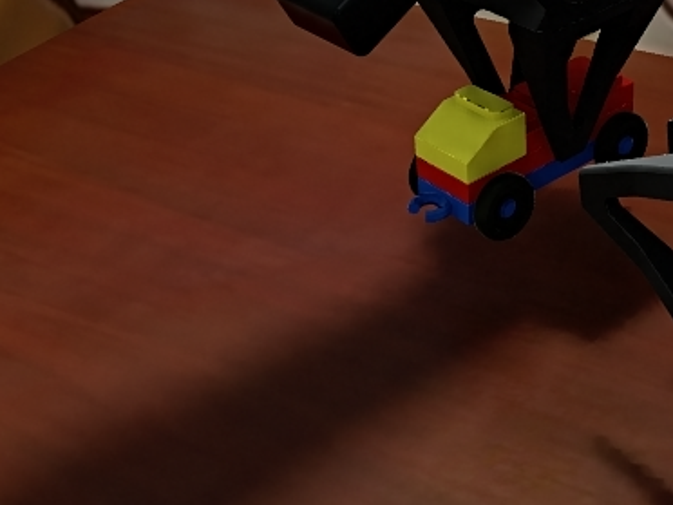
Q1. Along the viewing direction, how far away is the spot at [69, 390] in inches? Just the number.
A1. 20.9

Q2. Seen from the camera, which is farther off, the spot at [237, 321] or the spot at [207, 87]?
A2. spot at [207, 87]

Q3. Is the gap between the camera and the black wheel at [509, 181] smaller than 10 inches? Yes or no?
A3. no

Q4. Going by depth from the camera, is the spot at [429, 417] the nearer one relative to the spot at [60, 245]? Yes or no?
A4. yes

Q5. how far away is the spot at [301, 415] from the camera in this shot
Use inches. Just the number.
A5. 19.8

